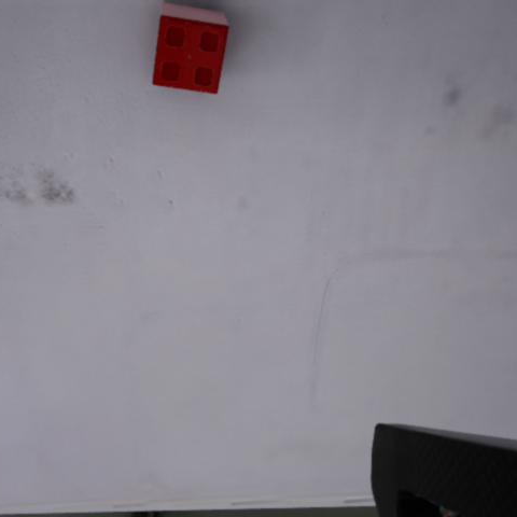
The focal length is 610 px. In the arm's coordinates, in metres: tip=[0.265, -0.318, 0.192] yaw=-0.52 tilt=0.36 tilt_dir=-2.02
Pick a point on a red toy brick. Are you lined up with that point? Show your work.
Red toy brick: pixel (173, 5)
Spot straight below the gripper: (166, 93)
Offset right in the picture ≈ 0.004 m
Offset up in the picture ≈ 0.045 m
Picture right, in the arm's axes = (cos(yaw), sin(yaw)) = (cos(-0.52), sin(-0.52)) = (0.868, -0.497)
Picture up, in the arm's axes = (-sin(yaw), cos(yaw)) = (0.497, 0.868)
Move = offset right * picture right + offset up * picture up = 0.004 * (0.868, -0.497) + 0.045 * (0.497, 0.868) = (0.026, 0.037) m
Goal = tip + move = (0.265, -0.318) + (0.026, 0.037) = (0.291, -0.281) m
Length of the move = sqrt(0.026^2 + 0.037^2) = 0.045 m
Lined up (within 0.02 m)? 0.045 >= 0.02, so no
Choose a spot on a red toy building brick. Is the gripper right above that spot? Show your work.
Red toy building brick: pixel (198, 64)
Spot straight below the gripper: (166, 93)
Offset right in the picture ≈ 0.016 m
Offset up in the picture ≈ 0.025 m
Picture right, in the arm's axes = (cos(yaw), sin(yaw)) = (cos(-0.52), sin(-0.52)) = (0.868, -0.497)
Picture up, in the arm's axes = (-sin(yaw), cos(yaw)) = (0.497, 0.868)
Move = offset right * picture right + offset up * picture up = 0.016 * (0.868, -0.497) + 0.025 * (0.497, 0.868) = (0.026, 0.014) m
Goal = tip + move = (0.265, -0.318) + (0.026, 0.014) = (0.291, -0.304) m
Length of the move = sqrt(0.026^2 + 0.014^2) = 0.030 m
Lined up (within 0.02 m)? 0.030 >= 0.02, so no
